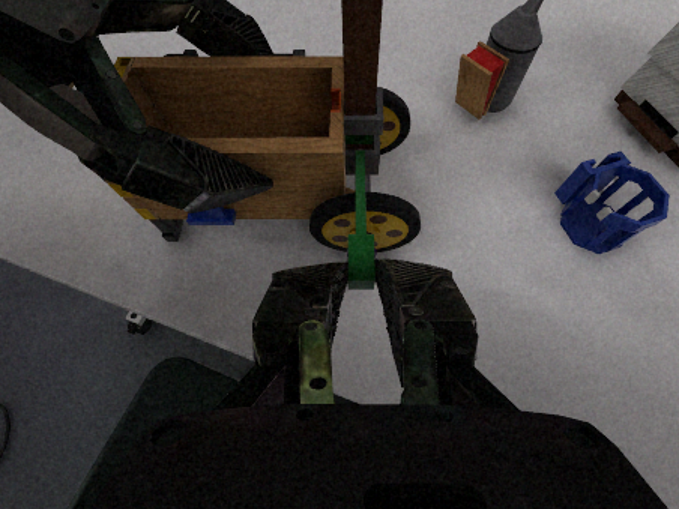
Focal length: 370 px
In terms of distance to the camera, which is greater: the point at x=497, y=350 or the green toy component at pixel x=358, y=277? point at x=497, y=350
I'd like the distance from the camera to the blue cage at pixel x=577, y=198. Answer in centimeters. 28.0
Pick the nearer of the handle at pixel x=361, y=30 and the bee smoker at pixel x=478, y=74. handle
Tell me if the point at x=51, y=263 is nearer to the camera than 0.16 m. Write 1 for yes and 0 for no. 0
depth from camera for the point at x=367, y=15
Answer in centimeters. 15.3
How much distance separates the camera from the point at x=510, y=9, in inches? 16.5
